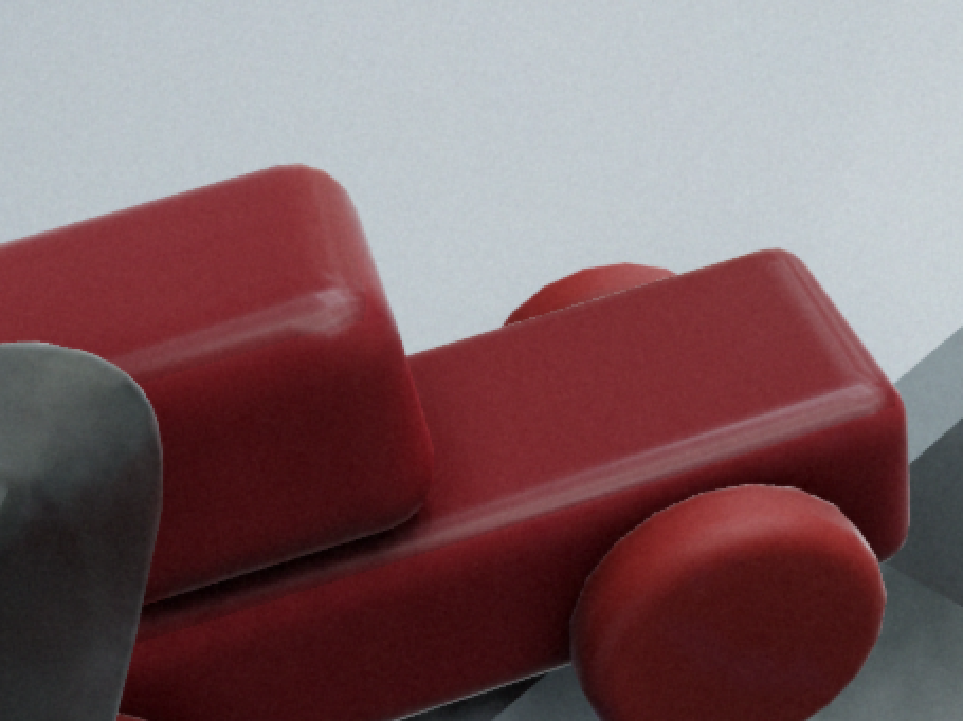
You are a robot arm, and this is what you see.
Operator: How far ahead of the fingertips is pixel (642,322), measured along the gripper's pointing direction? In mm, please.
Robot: 72 mm
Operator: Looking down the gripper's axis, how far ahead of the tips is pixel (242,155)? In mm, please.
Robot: 201 mm
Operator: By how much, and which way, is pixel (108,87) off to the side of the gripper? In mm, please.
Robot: 102 mm left
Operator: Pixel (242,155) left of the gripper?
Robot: Yes
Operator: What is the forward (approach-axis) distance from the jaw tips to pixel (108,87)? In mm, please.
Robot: 239 mm
